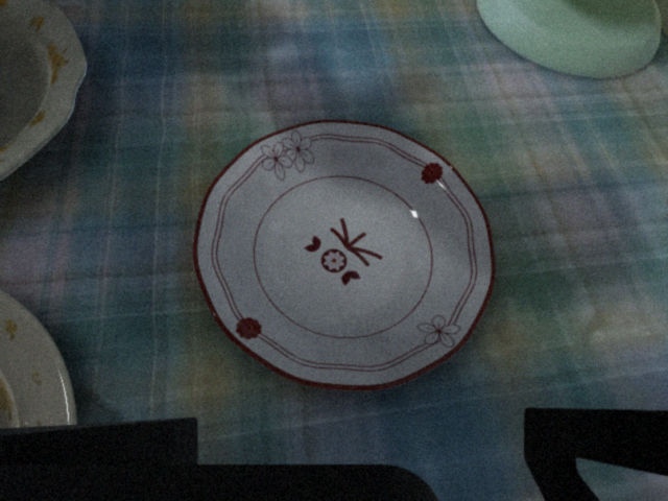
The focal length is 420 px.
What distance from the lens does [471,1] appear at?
422 mm

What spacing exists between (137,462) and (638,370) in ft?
0.983

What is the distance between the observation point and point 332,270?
0.273 metres

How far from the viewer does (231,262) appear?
9.92 inches

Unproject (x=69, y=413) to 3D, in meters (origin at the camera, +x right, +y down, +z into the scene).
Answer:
(-0.127, 0.078, 0.199)

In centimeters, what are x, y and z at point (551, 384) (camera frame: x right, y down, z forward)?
(13.5, 8.3, 25.8)

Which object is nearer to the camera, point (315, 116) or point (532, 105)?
point (315, 116)

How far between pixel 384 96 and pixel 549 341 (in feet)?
0.752

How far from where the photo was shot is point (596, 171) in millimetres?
336

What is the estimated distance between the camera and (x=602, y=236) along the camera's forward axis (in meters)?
0.309

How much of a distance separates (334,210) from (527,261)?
0.141 m

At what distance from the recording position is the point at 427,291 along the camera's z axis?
0.265 m

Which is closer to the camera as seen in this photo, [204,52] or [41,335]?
[41,335]

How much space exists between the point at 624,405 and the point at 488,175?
0.178 m

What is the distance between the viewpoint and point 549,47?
1.236 ft

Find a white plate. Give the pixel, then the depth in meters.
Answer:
[315,214], 0.290 meters

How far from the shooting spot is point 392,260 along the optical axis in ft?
0.918
